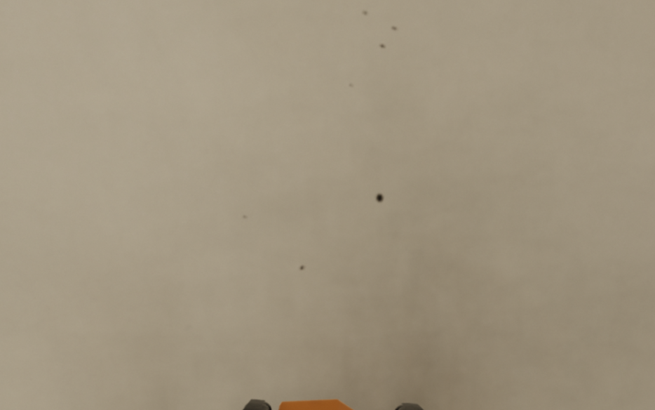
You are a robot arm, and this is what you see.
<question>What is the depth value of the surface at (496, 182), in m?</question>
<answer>Close to 0.169 m.</answer>
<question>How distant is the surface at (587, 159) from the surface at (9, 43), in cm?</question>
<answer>About 18.4 cm apart.</answer>
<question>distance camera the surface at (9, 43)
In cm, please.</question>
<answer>Maybe 14.9 cm.</answer>
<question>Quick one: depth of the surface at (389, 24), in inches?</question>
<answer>6.2 in.</answer>
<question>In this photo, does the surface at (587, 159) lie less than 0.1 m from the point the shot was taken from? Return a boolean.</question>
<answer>False</answer>
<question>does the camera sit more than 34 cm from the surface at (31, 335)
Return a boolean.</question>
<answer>False</answer>
